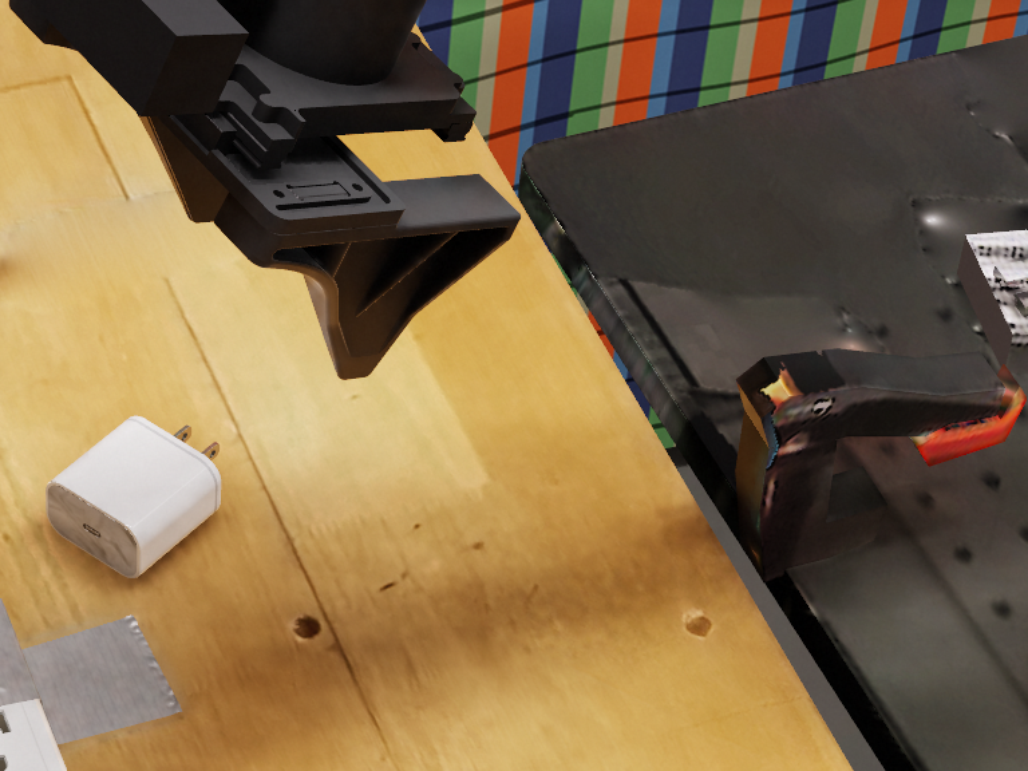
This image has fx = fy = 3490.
Give me the depth of the white charger at (159, 483). Give it in inches. Answer in a sentence.
Relative to the camera, the white charger at (159, 483) sits at a depth of 46 inches.
Measure the width of the white charger at (159, 483) from the image. Give it in inches. Answer in a sentence.
A gripper closing on the white charger at (159, 483) needs an opening of about 2 inches.
